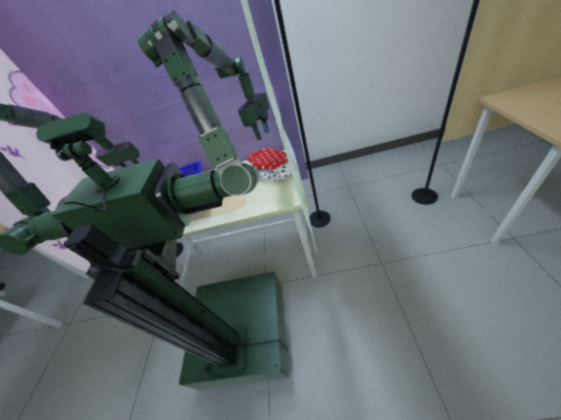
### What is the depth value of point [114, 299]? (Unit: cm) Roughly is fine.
In this image, the depth of point [114, 299] is roughly 56 cm.

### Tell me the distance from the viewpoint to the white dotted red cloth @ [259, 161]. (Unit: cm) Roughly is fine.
The white dotted red cloth @ [259, 161] sits 116 cm from the camera.

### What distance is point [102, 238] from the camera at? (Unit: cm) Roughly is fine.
From the viewpoint of this photo, point [102, 238] is 58 cm away.

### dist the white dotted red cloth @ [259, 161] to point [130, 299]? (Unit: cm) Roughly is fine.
Between the white dotted red cloth @ [259, 161] and point [130, 299], the distance is 78 cm.

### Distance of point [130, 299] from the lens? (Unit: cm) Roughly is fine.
The z-distance from the camera to point [130, 299] is 62 cm.

